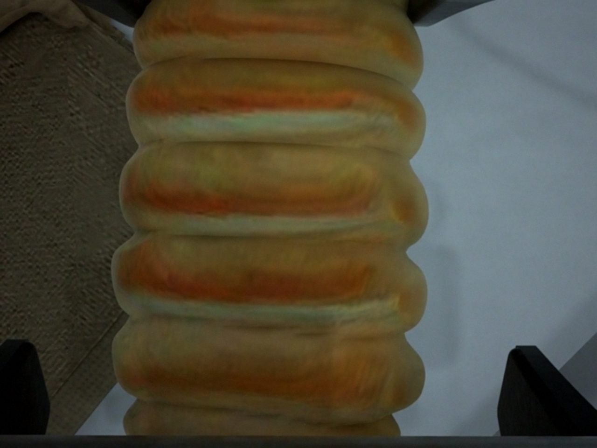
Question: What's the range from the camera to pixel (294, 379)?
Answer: roughly 136 millimetres

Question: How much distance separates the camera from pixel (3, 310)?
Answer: roughly 282 millimetres

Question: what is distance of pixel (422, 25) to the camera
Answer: roughly 166 millimetres

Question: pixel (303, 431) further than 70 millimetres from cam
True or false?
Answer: true

